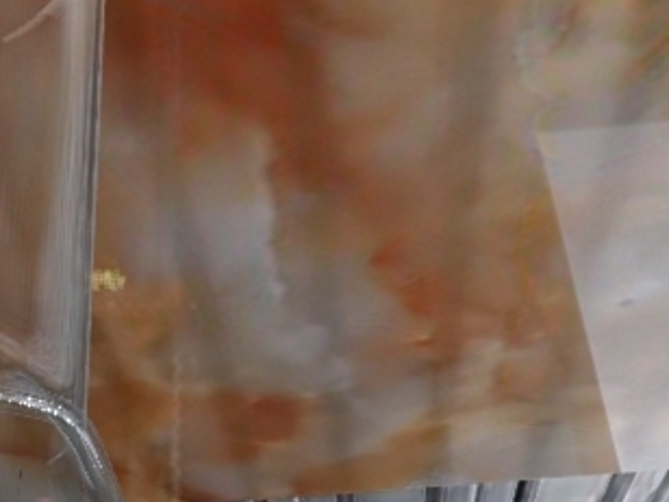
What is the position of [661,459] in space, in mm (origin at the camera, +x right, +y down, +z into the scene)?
(136, 88, 462)

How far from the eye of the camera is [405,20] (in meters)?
0.245

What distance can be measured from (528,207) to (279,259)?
0.074 m

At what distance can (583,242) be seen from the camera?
0.324m

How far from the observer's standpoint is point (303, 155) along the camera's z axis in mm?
280

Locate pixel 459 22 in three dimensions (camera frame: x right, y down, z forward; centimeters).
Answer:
(2.8, -5.2, 24.7)

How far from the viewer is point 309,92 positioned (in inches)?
10.28

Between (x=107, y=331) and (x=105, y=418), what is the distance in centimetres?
6.6

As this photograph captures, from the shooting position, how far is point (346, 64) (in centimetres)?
25.4

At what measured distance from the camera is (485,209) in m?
0.307

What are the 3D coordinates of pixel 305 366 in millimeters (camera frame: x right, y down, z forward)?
(-11, 41, 375)

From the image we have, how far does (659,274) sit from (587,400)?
8.6 cm

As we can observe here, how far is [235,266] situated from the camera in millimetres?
321

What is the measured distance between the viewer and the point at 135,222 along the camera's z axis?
29.8cm

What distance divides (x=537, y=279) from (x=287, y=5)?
141 mm

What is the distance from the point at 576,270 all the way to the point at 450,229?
0.159 feet

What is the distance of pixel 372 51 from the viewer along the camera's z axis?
0.826 feet
